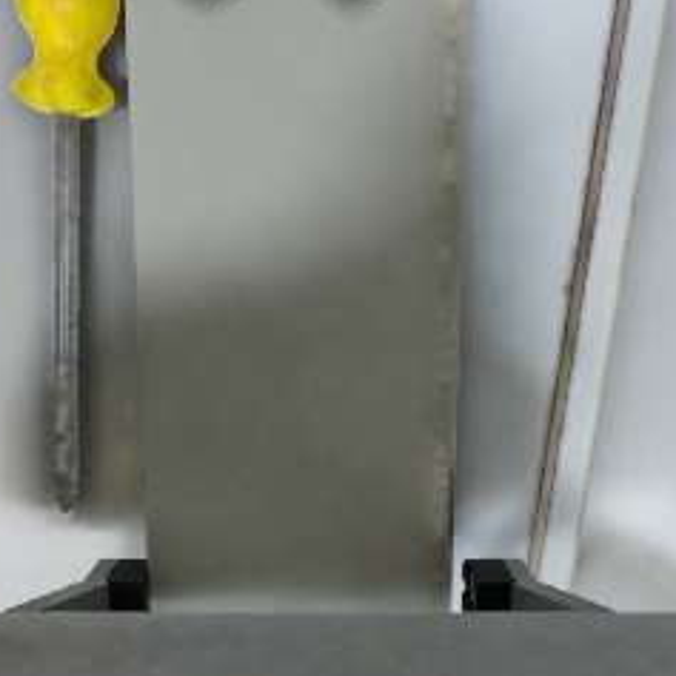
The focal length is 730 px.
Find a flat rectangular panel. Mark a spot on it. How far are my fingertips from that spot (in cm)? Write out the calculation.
Where the fingertips would meet: pixel (311, 583), depth ≈ 19.0 cm
Flat rectangular panel: pixel (300, 223), depth ≈ 16.9 cm
Forward = object depth − fingertip depth = 16.9 − 19.0 = -2.1 cm
Right of the fingertips ≈ -0.2 cm
Down from the fingertips ≈ -9.0 cm
Total distance = √(forward² + right² + down²) = √((-2.1)² + (-0.2)² + (-9.0)²) = 9.2 cm
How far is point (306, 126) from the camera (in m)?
0.166
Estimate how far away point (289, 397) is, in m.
0.175
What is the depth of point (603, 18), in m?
0.192
